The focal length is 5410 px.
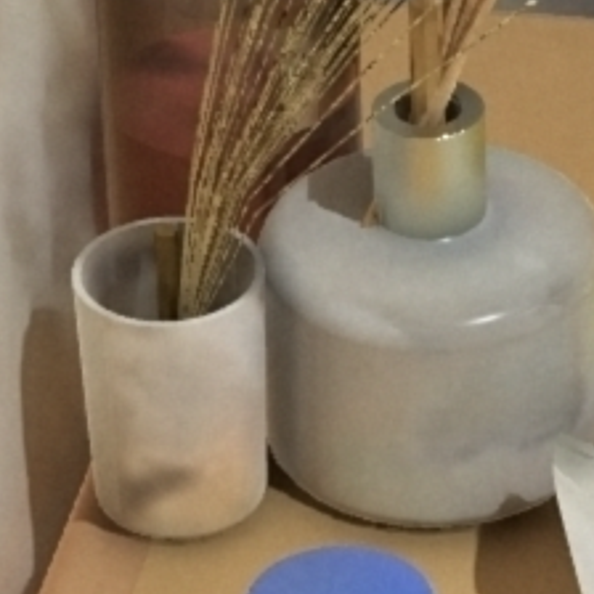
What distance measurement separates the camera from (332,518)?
1.303m

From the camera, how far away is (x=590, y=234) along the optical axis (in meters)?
1.291

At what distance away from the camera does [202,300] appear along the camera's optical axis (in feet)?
4.198

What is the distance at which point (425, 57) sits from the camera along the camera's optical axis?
4.142ft

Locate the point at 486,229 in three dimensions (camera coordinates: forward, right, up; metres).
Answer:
(1.286, 0.045, 0.016)

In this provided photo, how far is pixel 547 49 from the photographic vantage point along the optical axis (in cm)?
147.2

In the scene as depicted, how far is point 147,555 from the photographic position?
129.4 centimetres

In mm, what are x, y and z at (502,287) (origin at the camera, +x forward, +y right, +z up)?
(1271, 48, 2)

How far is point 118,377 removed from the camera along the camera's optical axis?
1271 millimetres

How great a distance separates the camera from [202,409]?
1274 millimetres

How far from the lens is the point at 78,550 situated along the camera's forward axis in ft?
4.263
